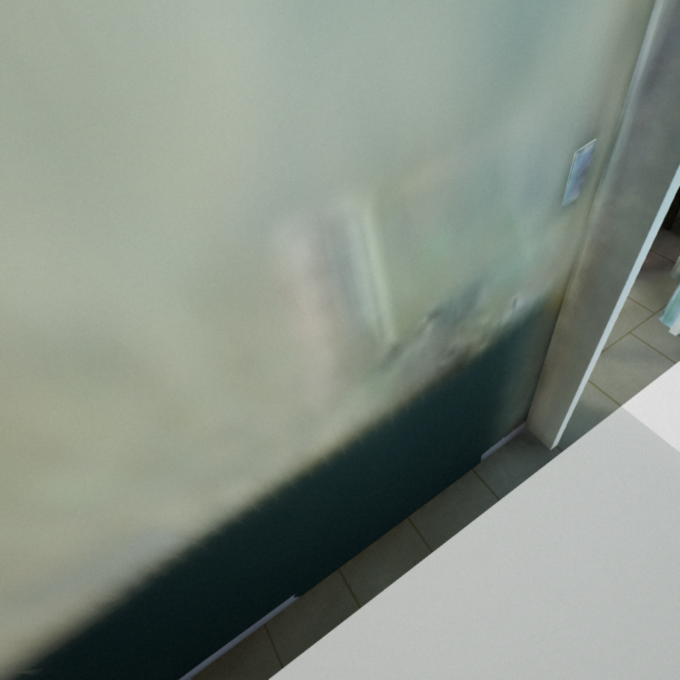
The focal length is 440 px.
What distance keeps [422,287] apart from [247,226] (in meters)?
0.36

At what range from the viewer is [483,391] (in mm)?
1252

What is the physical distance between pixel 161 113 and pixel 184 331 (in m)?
0.25

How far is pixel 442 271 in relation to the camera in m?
0.77

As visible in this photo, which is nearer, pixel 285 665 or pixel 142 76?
pixel 142 76

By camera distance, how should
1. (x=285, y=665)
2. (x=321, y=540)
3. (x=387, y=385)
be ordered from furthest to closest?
(x=285, y=665) > (x=321, y=540) > (x=387, y=385)

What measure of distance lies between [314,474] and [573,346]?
811 millimetres

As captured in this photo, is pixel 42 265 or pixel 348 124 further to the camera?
pixel 348 124

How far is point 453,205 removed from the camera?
0.67 metres

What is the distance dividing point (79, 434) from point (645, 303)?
2271 mm

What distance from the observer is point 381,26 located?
17.32 inches

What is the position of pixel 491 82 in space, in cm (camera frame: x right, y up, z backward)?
(19.4, 32.9, -55.9)

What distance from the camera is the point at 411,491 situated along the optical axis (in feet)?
4.87

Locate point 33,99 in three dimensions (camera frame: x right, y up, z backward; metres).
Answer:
(-0.234, 0.184, -0.335)

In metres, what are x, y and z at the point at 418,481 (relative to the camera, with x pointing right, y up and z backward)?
(0.259, -0.469, -1.454)

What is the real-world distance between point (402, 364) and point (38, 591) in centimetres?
75.4

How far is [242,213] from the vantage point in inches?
19.26

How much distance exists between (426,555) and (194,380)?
131.7cm

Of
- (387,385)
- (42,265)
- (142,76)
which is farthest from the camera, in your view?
(387,385)

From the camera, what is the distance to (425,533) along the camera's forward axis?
1.63 m

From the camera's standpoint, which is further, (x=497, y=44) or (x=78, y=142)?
(x=497, y=44)

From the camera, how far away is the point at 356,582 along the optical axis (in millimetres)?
1581

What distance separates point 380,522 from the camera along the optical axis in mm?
1528
